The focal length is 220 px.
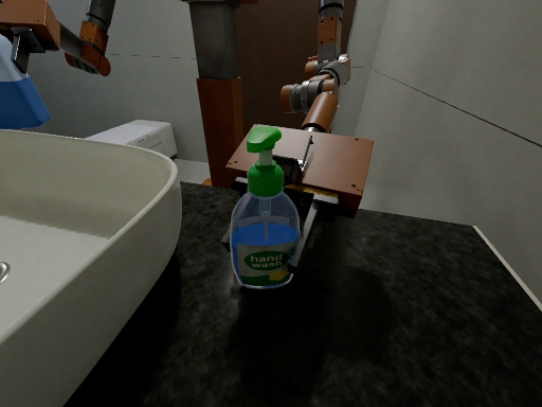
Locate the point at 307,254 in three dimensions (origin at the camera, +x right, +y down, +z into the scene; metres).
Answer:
(0.054, 0.076, 0.319)

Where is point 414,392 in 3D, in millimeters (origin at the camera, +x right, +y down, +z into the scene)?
(128, 169, 194)

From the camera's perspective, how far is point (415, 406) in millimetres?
186

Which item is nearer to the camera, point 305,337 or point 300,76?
point 305,337

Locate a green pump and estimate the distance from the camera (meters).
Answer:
(263, 179), 0.160 meters

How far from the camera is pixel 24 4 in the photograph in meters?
0.398

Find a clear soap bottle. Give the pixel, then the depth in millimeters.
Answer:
(257, 227), 180 millimeters

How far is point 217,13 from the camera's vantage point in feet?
2.273

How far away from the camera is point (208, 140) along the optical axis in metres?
0.943

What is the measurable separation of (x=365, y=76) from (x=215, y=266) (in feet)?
5.886

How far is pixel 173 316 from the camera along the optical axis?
0.791 feet

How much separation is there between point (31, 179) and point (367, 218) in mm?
570

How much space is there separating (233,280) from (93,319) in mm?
149

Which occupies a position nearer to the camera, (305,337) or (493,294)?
(305,337)

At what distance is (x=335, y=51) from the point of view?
0.568m

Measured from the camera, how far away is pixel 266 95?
1772 mm

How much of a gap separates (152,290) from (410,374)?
0.942 feet

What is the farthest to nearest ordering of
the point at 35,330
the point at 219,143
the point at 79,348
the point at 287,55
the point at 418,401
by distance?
1. the point at 287,55
2. the point at 219,143
3. the point at 418,401
4. the point at 79,348
5. the point at 35,330

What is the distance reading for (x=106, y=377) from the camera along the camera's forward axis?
0.641 feet
